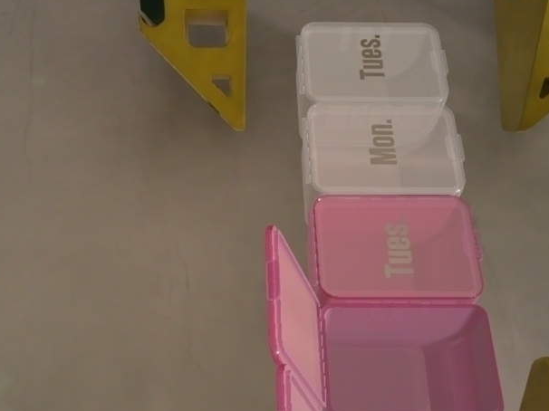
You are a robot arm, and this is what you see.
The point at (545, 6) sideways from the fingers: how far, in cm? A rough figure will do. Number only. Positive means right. 8
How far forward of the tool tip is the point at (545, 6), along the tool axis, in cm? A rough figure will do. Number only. 13
